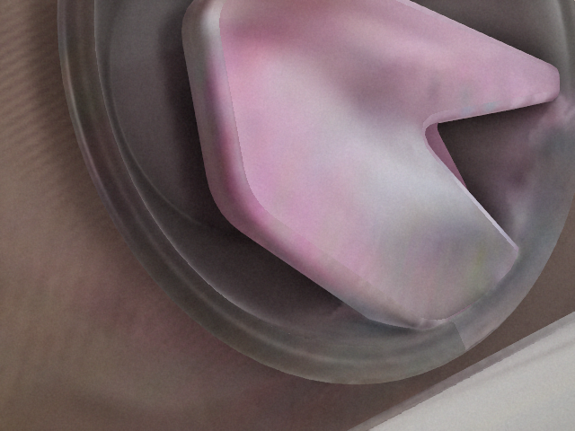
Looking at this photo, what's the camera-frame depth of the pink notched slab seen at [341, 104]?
Roughly 53.0 cm

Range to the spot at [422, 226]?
Roughly 54.3 cm

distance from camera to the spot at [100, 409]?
Roughly 54.3 cm

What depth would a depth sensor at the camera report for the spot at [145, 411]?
Roughly 55.1 cm

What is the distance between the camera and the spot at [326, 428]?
Roughly 58.5 cm

